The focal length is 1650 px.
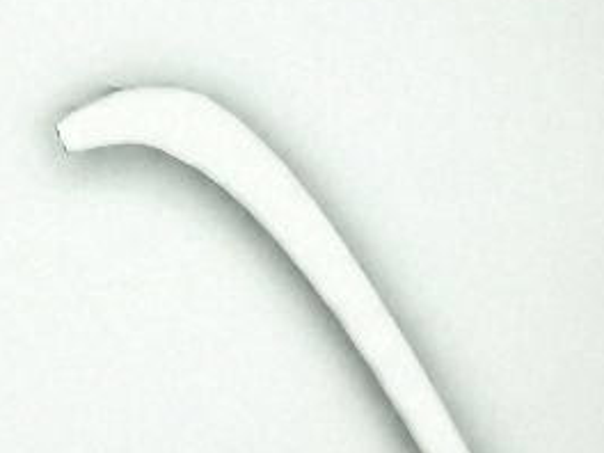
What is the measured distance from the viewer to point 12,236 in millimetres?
278

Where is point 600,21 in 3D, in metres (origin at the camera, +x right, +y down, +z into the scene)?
(0.053, -0.037, 0.301)

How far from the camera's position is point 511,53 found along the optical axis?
29.8 centimetres

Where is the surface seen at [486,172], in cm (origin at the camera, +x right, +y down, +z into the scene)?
(3.2, -1.0, 29.3)

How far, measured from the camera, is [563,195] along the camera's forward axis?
29.5cm

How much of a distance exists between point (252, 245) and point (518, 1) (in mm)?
66

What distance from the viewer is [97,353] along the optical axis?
10.90 inches

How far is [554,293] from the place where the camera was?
0.291 m

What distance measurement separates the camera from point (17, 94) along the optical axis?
0.926 feet

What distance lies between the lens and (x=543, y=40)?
29.9cm

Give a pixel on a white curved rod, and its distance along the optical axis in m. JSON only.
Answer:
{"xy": [257, 188], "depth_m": 0.276}

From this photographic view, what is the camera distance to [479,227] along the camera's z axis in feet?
0.955
